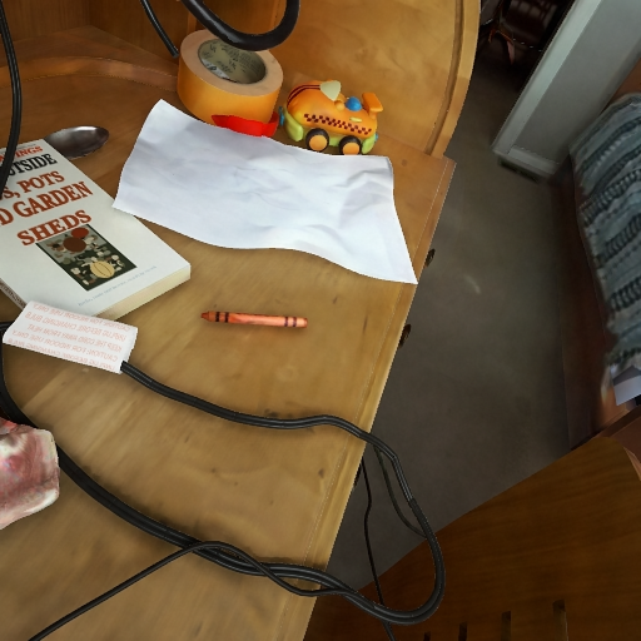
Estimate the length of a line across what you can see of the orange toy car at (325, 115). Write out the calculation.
True span ≈ 12.3 cm
Endpoints: (279, 107), (376, 125)
Span in the image = √((376 − 279)² + (125 − 107)²) = 99 px
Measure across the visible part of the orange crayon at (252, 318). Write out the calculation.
True span ≈ 7.9 cm
Endpoints: (201, 315), (307, 323)
Span in the image = √((307 − 201)² + (323 − 315)²) = 106 px
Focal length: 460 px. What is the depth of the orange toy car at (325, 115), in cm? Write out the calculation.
Distance from the camera = focal length × true span ÷ span in the image = 460 × 12.3 ÷ 99 = 57.2 cm
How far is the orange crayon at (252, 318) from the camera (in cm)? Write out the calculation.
Distance from the camera = focal length × true span ÷ span in the image = 460 × 7.9 ÷ 106 = 34.3 cm
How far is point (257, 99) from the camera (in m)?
0.517
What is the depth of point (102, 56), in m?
0.535
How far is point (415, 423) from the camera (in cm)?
125.3
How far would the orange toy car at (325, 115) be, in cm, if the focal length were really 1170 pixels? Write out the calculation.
Distance from the camera = focal length × true span ÷ span in the image = 1170 × 12.3 ÷ 99 = 145.4 cm
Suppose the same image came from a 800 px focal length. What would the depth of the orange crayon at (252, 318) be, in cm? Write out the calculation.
Distance from the camera = focal length × true span ÷ span in the image = 800 × 7.9 ÷ 106 = 59.6 cm
